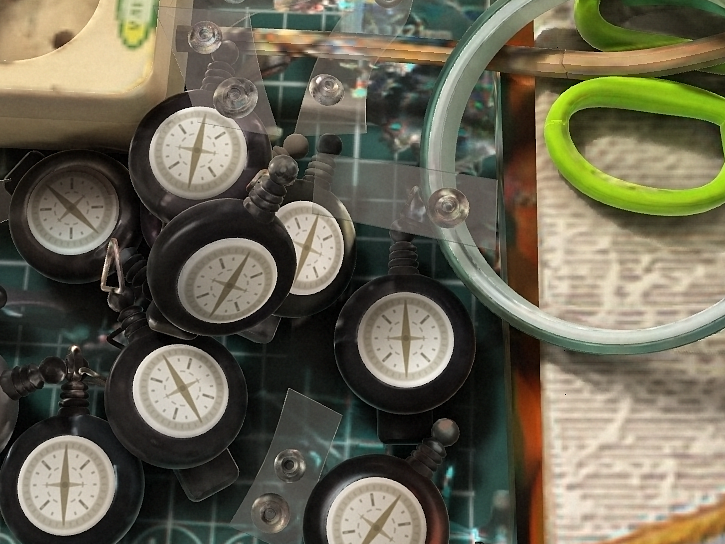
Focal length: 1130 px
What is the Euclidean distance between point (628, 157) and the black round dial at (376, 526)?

0.101 m

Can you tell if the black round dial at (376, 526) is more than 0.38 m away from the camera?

no

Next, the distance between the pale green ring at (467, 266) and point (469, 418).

0.040 m

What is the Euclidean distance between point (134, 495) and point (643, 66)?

0.147 m

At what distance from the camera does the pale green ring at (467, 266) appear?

0.254 m

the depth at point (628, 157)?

0.261 m

